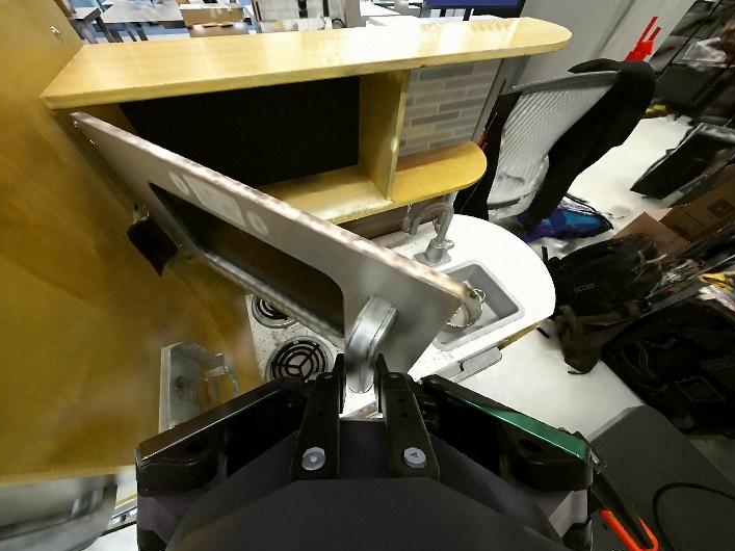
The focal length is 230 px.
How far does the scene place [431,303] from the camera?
10.4 centimetres

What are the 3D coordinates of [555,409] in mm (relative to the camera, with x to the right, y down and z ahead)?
(757, 544, 964)

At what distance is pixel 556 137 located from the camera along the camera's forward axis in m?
0.901

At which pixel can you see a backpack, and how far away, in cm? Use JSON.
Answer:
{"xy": [579, 333], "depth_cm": 102.2}

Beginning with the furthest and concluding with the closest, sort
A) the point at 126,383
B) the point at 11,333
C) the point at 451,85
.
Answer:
the point at 451,85 → the point at 126,383 → the point at 11,333

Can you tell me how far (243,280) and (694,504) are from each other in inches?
21.87

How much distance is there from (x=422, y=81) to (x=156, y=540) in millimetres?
534

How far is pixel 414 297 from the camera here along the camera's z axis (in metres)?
0.109

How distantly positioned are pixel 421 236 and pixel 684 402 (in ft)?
4.065

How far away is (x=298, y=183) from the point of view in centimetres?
41.1

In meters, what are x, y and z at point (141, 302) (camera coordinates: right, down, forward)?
(-0.191, 0.023, 0.187)

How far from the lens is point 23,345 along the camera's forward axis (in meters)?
0.099

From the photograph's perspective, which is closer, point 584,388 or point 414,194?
point 414,194

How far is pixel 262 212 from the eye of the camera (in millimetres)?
125

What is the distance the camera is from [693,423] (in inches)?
35.41

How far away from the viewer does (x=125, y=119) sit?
0.268 meters

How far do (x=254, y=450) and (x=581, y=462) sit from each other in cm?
10.5

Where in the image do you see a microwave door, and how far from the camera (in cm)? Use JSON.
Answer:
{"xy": [277, 251], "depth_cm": 17.0}

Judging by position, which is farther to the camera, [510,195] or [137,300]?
[510,195]
